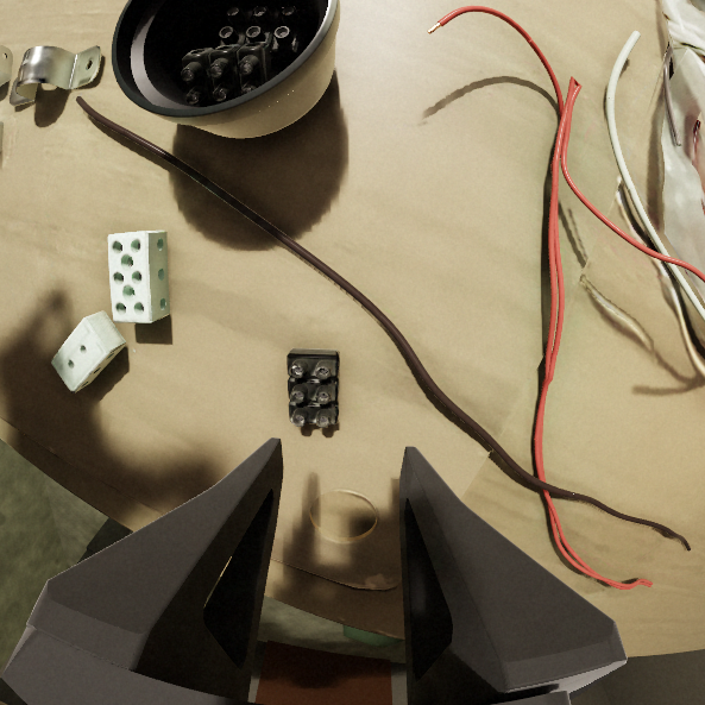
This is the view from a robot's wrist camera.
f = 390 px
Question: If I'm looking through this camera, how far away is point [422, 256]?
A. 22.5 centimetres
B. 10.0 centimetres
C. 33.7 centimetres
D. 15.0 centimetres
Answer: D.

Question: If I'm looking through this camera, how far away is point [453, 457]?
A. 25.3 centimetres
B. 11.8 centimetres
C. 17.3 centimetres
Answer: C.

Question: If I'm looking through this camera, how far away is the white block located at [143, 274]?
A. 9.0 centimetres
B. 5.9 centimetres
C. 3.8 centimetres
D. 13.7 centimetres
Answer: D.

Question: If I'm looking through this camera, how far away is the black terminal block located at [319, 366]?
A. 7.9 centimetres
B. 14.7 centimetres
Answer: B.

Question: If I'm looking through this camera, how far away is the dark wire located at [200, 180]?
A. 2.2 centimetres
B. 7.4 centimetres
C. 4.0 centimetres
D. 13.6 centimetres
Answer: D.

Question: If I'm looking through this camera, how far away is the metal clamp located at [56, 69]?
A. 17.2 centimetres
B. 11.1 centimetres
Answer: B.

